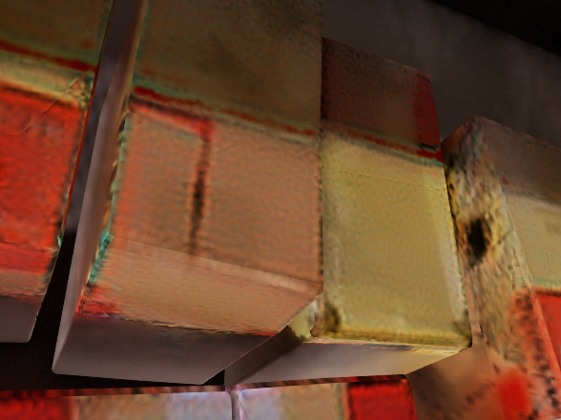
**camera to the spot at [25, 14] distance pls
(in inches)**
It's 7.0 inches away.

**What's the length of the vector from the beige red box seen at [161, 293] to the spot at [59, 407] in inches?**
About 1.5 inches apart.

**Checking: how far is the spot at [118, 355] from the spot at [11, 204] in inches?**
approx 2.9 inches

